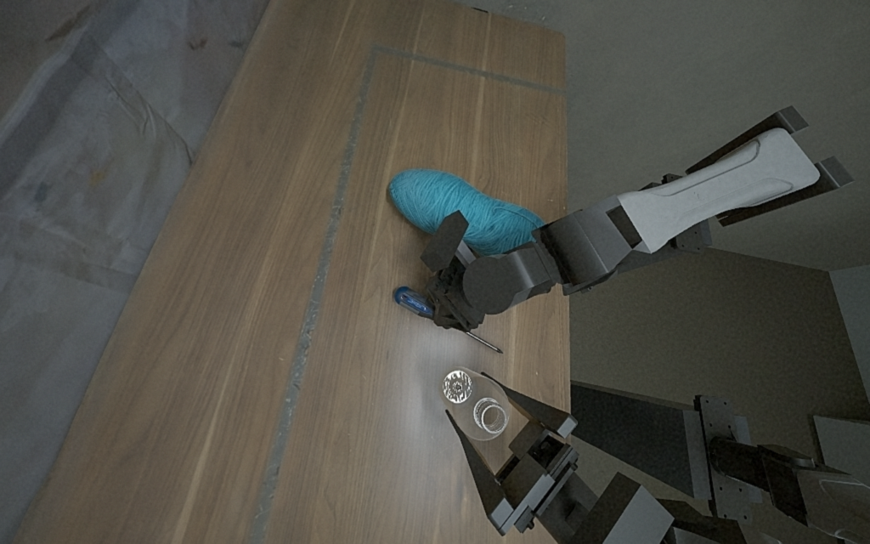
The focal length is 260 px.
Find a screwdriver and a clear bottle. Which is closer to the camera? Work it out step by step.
Screwdriver: pixel (422, 303), depth ≈ 43.6 cm
Clear bottle: pixel (468, 389), depth ≈ 27.4 cm
Depths: 27.4 < 43.6
Answer: clear bottle
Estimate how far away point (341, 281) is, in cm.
45.9
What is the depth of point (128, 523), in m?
0.34
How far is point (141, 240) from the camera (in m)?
0.41
